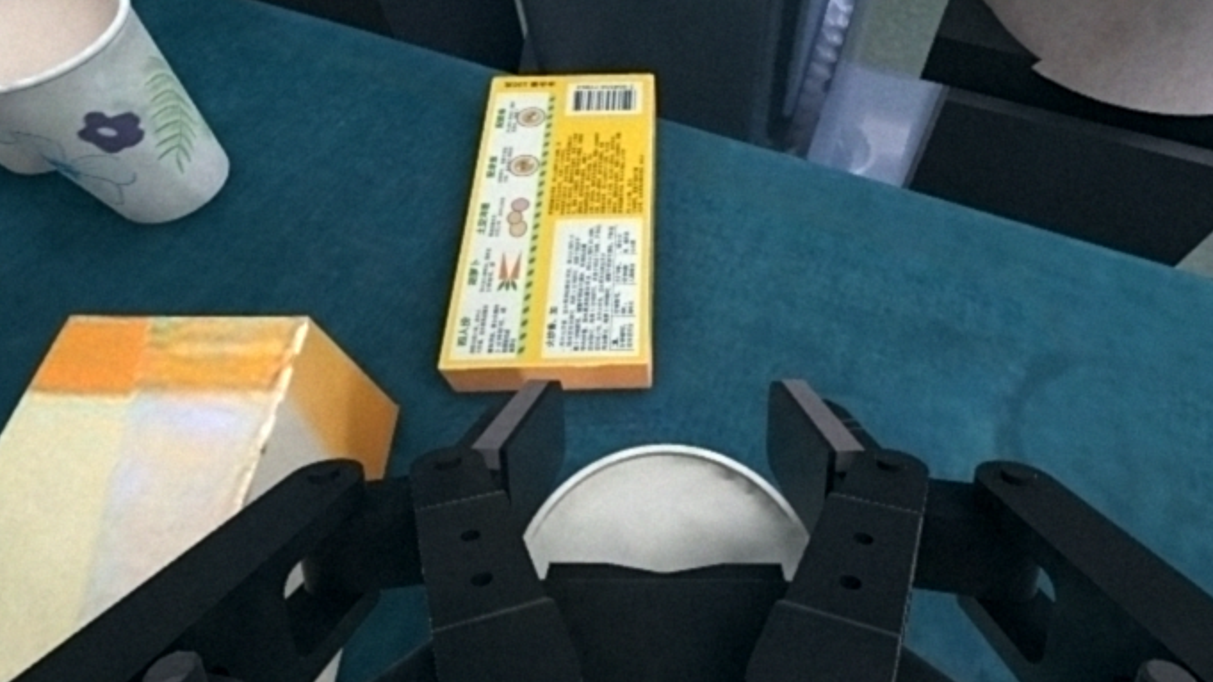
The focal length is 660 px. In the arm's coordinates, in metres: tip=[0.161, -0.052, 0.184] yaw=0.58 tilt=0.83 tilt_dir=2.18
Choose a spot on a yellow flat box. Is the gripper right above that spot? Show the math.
Yellow flat box: pixel (590, 214)
Spot straight below the gripper: (673, 515)
Error right in the image ≈ -0.033 m
Error up in the image ≈ 0.116 m
Image right, in the arm's axes = (cos(yaw), sin(yaw)) = (cos(0.58), sin(0.58)) = (0.836, 0.548)
Image up, in the arm's axes = (-sin(yaw), cos(yaw)) = (-0.548, 0.836)
Move = error right × image right + error up × image up = -0.033 × (0.836, 0.548) + 0.116 × (-0.548, 0.836) = (-0.091, 0.079) m
Target = tip + move = (0.161, -0.052) + (-0.091, 0.079) = (0.070, 0.027) m
Length of the move = √((-0.091)² + 0.079²) = 0.121 m
Lined up (within 0.02 m)? 0.121 ≥ 0.02, so no
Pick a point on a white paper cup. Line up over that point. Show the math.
White paper cup: pixel (84, 63)
Spot straight below the gripper: (673, 515)
Error right in the image ≈ -0.208 m
Error up in the image ≈ 0.141 m
Image right, in the arm's axes = (cos(yaw), sin(yaw)) = (cos(0.58), sin(0.58)) = (0.836, 0.548)
Image up, in the arm's axes = (-sin(yaw), cos(yaw)) = (-0.548, 0.836)
Move = error right × image right + error up × image up = -0.208 × (0.836, 0.548) + 0.141 × (-0.548, 0.836) = (-0.251, 0.004) m
Target = tip + move = (0.161, -0.052) + (-0.251, 0.004) = (-0.090, -0.048) m
Length of the move = √((-0.251)² + 0.004²) = 0.251 m
Lined up before the move (within 0.02 m)? 0.251 ≥ 0.02, so no
